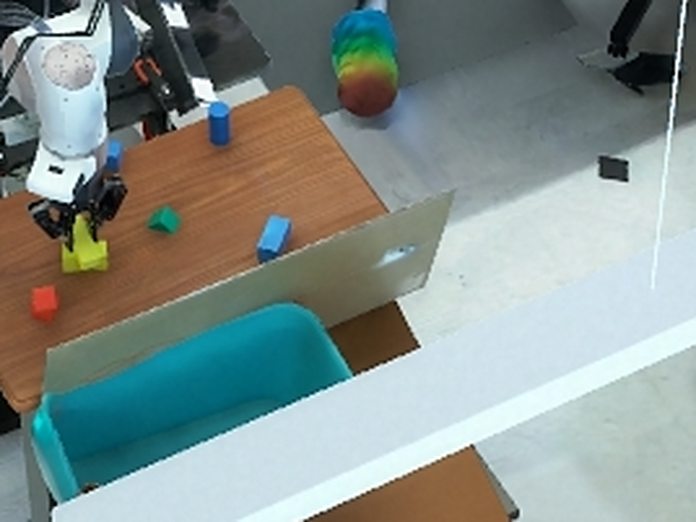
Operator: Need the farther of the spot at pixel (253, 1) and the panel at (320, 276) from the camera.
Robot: spot at pixel (253, 1)
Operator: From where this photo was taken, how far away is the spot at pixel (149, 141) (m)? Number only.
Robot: 4.79
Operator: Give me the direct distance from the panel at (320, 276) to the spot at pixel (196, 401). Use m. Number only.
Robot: 0.24
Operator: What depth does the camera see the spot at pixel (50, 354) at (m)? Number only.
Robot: 4.35
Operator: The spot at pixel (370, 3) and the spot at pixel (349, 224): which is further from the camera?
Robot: spot at pixel (370, 3)
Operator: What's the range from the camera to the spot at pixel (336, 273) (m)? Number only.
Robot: 4.58
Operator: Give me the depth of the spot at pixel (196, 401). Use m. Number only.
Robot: 4.61
